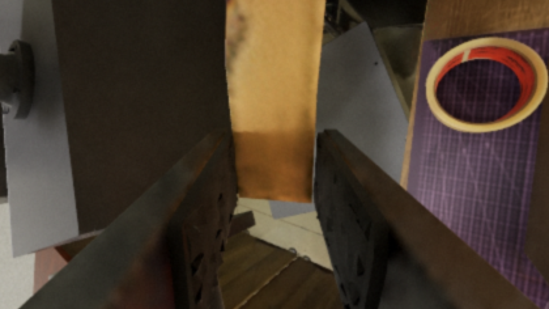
If the gripper were to line up with the tape roll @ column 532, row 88, would it shift left or right? Reply in plain English.
The tape roll is positioned to the gripper's right.
Would a 3.9 inches advance of the TCP along its approach vector fall short of the tape roll?
yes
